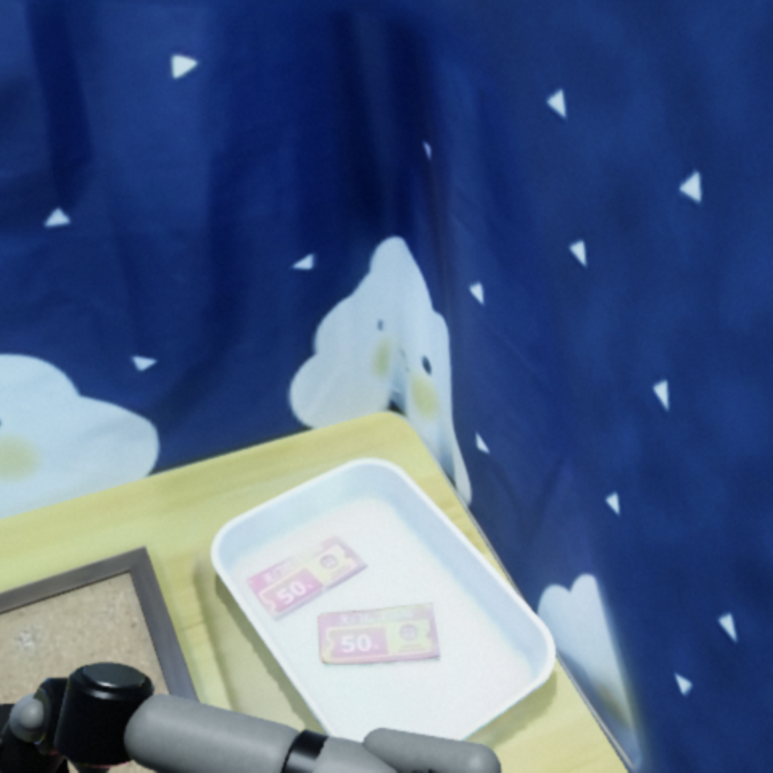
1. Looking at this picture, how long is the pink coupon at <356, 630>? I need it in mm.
127
